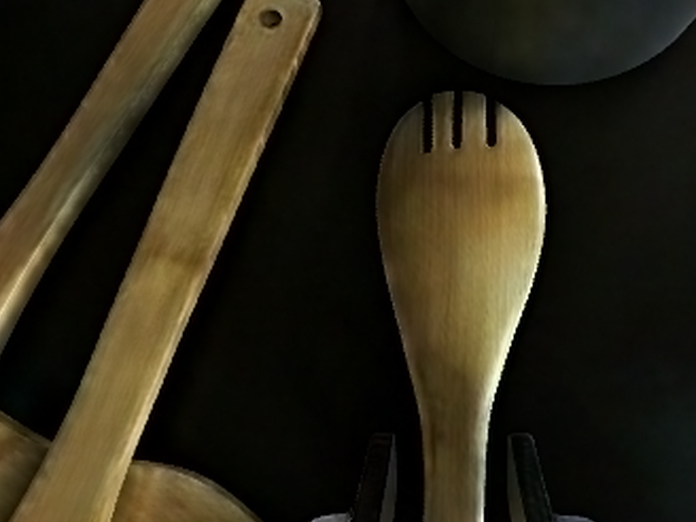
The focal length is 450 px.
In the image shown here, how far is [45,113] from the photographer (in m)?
0.193

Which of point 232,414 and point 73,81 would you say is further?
point 73,81

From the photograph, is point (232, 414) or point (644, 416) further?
point (232, 414)

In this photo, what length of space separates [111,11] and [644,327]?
0.759ft

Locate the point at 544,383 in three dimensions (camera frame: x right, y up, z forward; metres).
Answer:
(0.067, -0.040, 0.143)

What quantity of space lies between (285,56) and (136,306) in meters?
0.096

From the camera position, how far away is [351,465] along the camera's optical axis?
156mm

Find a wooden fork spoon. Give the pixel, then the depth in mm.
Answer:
(448, 266), 143 mm

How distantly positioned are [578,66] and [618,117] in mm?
27

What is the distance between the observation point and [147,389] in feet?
0.513

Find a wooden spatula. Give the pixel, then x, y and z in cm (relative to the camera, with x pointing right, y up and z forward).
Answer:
[100, 433], at (-6.6, -4.8, 15.6)

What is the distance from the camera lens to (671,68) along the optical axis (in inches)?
5.42

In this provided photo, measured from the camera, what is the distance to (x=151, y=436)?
0.566ft

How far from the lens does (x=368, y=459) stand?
0.129 meters

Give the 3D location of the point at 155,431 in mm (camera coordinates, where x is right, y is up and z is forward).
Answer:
(-57, -54, 172)

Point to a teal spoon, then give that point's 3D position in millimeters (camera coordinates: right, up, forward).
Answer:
(3,266), at (-105, 1, 175)

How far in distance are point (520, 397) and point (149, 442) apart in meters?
0.122

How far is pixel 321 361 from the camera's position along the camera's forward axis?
0.528ft

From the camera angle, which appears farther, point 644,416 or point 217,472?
point 217,472

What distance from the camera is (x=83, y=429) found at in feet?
0.514
